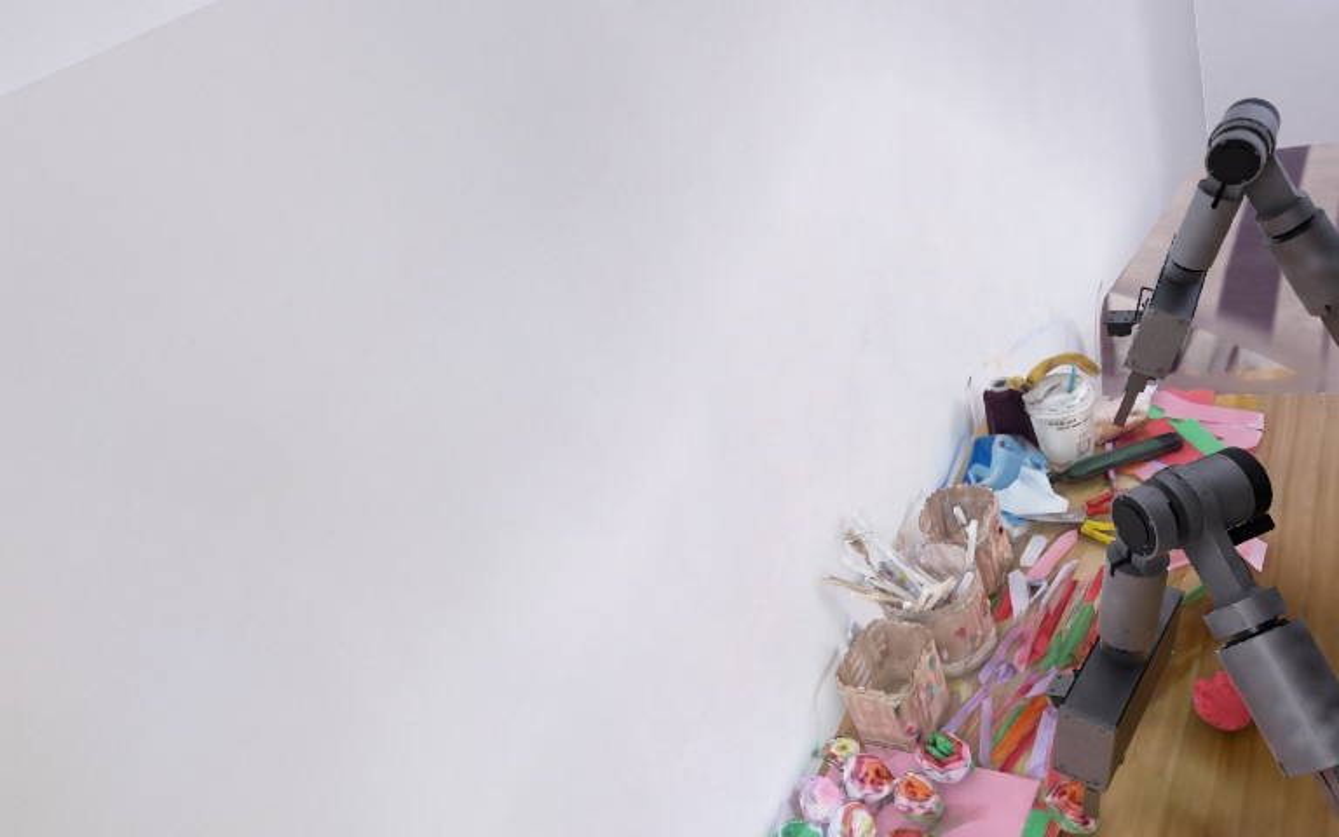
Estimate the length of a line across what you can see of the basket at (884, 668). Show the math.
Physical size ≈ 11.1 cm
Edge pixels: (844, 700), (942, 672)
Size in the image = √((942 − 844)² + (700 − 672)²) = 102 px
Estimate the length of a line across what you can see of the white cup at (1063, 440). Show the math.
Physical size ≈ 6.9 cm
Edge pixels: (1039, 446), (1094, 434)
Size in the image = √((1094 − 1039)² + (446 − 434)²) = 56 px
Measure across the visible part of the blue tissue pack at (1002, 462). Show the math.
Physical size ≈ 10.3 cm
Edge pixels: (968, 462), (1049, 462)
Size in the image = 1049 − 968 = 81 px
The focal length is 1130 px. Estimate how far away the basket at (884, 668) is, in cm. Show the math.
Depth = focal length × physical size ÷ size in the image = 1130 × 11.1 ÷ 102 = 123.0 cm
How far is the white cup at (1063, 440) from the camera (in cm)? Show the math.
Depth = focal length × physical size ÷ size in the image = 1130 × 6.9 ÷ 56 = 139.2 cm
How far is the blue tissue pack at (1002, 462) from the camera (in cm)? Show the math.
Depth = focal length × physical size ÷ size in the image = 1130 × 10.3 ÷ 81 = 143.7 cm
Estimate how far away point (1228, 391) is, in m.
1.86
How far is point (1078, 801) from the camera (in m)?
1.02
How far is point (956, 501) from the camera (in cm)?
139.6
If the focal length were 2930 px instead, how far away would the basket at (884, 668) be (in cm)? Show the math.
Depth = focal length × physical size ÷ size in the image = 2930 × 11.1 ÷ 102 = 318.9 cm
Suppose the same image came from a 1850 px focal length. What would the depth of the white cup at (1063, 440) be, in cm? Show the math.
Depth = focal length × physical size ÷ size in the image = 1850 × 6.9 ÷ 56 = 227.9 cm
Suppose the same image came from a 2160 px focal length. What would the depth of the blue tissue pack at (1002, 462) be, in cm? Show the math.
Depth = focal length × physical size ÷ size in the image = 2160 × 10.3 ÷ 81 = 274.7 cm
